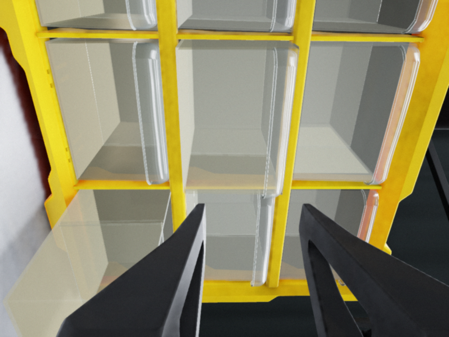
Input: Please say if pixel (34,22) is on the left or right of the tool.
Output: left
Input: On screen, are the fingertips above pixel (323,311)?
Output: yes
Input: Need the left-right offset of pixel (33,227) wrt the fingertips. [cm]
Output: left by 16.5 centimeters
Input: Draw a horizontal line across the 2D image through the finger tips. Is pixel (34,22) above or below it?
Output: above
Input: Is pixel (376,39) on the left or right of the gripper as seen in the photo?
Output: right
